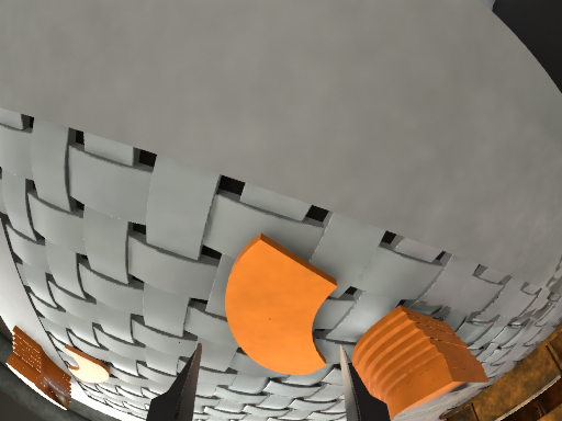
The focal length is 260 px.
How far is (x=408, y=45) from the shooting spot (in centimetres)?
6.4

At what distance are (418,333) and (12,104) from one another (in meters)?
0.22

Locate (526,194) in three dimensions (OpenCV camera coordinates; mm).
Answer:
(117, -8, 88)

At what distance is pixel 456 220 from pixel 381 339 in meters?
0.07

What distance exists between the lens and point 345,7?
0.194 feet

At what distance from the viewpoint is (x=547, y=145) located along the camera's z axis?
75mm

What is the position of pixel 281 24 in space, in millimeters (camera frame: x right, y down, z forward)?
(0, -53, 63)

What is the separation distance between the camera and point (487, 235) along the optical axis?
3.88 inches

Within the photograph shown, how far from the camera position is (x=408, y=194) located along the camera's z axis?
8.9 cm

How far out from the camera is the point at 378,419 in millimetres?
68

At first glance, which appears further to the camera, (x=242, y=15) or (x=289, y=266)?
(x=289, y=266)

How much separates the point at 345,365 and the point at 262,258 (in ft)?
0.19

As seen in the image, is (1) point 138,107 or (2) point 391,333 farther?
(2) point 391,333

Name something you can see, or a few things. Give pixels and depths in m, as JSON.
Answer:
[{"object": "stacked scale", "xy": [441, 391], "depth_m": 0.093}]

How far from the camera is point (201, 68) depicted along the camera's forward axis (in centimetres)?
6.9

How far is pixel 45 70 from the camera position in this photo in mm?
62

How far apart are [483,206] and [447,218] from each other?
0.02m
